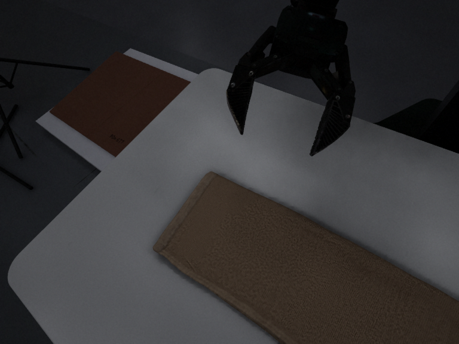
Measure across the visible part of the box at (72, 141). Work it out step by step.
Actual size ≈ 11.1 cm
Endpoints: (68, 147), (80, 133)
Apparent size = √((80 − 68)² + (147 − 133)²) = 18 px
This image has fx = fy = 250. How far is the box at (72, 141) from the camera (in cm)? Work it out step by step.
Depth = focal length × actual size / apparent size = 250 × 11.1 / 18 = 154.2 cm
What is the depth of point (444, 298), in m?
0.312
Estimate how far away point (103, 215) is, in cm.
46.3
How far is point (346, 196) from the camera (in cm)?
41.6
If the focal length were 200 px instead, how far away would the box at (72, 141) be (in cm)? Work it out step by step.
Depth = focal length × actual size / apparent size = 200 × 11.1 / 18 = 123.3 cm
